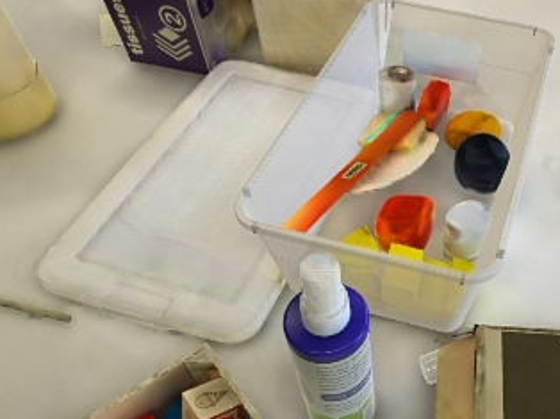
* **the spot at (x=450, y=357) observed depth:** 0.42 m
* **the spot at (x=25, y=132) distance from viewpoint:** 0.71 m
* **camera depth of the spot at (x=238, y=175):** 0.62 m
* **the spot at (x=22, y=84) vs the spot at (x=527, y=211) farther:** the spot at (x=22, y=84)
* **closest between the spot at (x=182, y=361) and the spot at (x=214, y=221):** the spot at (x=182, y=361)
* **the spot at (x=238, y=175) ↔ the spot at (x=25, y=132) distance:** 0.24 m
